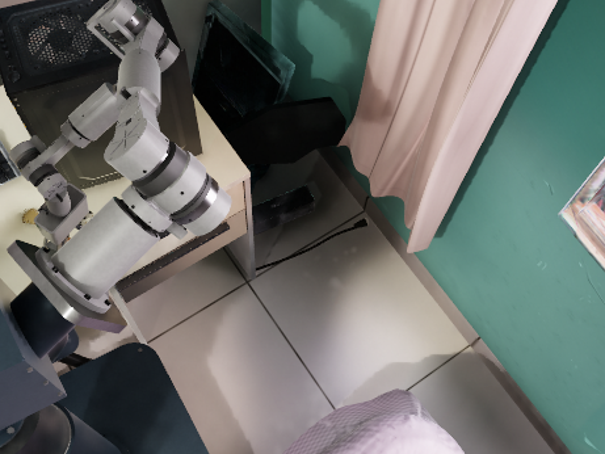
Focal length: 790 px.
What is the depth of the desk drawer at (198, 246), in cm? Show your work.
Physical size ≈ 35.6 cm
Opposite edges: (120, 293), (245, 219)
Size in the image = √((245 - 120)² + (293 - 219)²) = 145 px
Distance from the camera = focal length × physical size / size in the image = 790 × 35.6 / 145 = 194.0 cm
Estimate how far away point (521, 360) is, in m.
2.300
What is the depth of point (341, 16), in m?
2.032
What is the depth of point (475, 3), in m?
1.345
